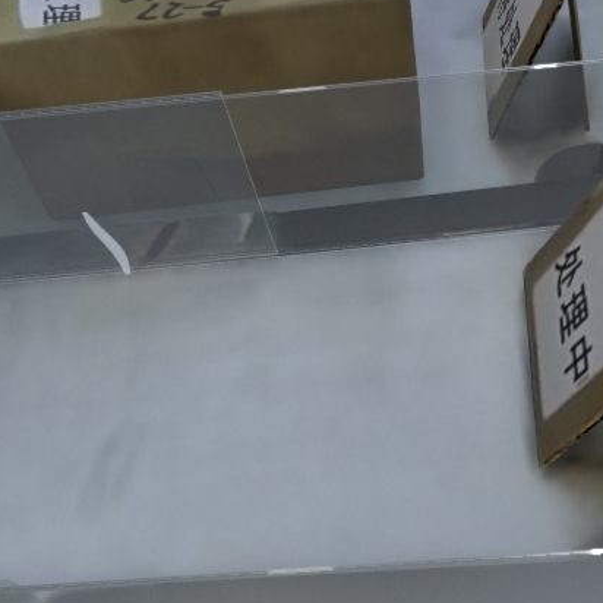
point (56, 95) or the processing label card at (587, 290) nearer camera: The processing label card at (587, 290)
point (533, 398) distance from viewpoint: 406 mm
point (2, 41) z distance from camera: 438 mm
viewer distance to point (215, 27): 428 mm
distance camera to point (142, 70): 446 mm
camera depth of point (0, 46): 438 mm
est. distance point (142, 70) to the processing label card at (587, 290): 230 mm
